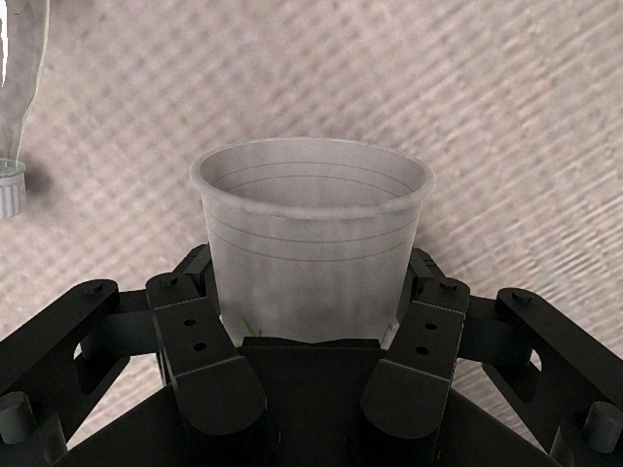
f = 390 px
The range from the camera to point (529, 8) is nineteen centimetres.
By my estimate, point (483, 459) is six centimetres from the camera.
Depth-wise, of point (220, 365) and point (253, 146), the nearer is point (220, 365).
The photo places point (71, 140) at a depth of twenty-one centimetres.
Out of point (120, 353) and point (587, 406), the one further from the camera is point (120, 353).
As the crow flies, point (529, 8) to point (120, 353) is twenty-two centimetres.
The actual distance between point (483, 459) and point (220, 365) is close to four centimetres.
